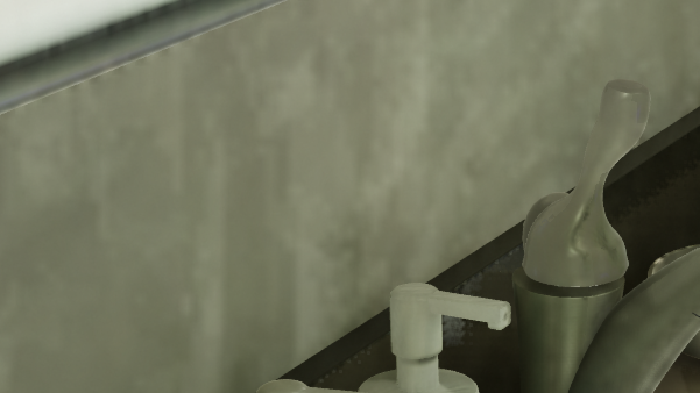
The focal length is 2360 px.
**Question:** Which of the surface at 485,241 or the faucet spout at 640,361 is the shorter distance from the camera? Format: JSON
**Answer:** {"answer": "faucet spout at 640,361"}

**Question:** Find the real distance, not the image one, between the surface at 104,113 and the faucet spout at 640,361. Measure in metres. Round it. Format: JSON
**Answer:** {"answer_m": 0.3}

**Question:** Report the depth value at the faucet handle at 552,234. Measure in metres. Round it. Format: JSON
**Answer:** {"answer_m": 1.2}

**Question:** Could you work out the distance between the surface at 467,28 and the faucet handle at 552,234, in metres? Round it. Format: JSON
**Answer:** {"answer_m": 0.2}

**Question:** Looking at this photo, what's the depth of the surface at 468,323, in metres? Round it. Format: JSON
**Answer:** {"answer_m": 1.3}

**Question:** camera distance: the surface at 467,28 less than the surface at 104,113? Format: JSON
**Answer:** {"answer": false}

